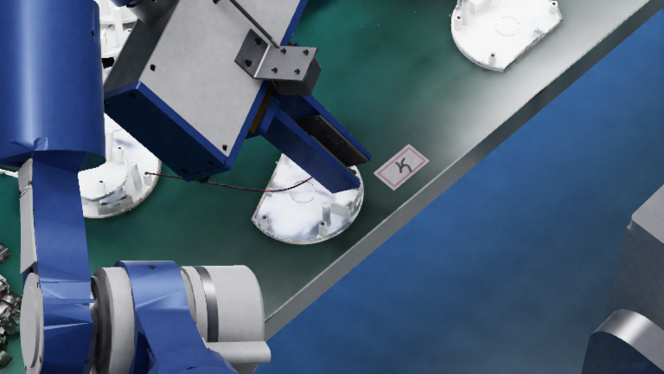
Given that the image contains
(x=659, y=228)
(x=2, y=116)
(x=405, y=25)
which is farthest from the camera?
(x=405, y=25)

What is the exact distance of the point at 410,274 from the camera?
2008mm

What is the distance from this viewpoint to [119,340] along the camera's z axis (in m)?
0.85

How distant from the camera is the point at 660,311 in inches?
28.72

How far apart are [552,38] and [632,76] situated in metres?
0.98

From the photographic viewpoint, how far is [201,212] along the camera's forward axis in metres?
1.14

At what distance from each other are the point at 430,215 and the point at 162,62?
110.6cm

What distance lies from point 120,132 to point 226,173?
0.274ft

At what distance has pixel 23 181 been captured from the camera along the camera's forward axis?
2.889 feet

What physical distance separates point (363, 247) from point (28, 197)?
0.32m

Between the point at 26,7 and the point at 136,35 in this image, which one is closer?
the point at 26,7

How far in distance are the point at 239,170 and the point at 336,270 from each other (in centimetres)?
10.4

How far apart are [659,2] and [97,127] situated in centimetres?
54.1

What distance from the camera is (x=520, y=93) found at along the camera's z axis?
118.9 cm

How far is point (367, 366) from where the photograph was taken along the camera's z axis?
193.9 cm

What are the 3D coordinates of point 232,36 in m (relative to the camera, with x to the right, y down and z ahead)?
(-0.063, -0.094, 1.019)

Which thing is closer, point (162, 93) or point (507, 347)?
point (162, 93)

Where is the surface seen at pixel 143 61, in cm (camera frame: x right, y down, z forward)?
(-11.3, -7.5, 97.6)

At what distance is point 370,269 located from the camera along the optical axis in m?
2.01

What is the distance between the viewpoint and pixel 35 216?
863mm

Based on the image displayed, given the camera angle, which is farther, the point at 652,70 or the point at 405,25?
the point at 652,70

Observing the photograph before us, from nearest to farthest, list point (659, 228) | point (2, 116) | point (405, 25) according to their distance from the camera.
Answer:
point (659, 228) < point (2, 116) < point (405, 25)

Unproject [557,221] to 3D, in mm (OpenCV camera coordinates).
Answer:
(283, 43, 2045)
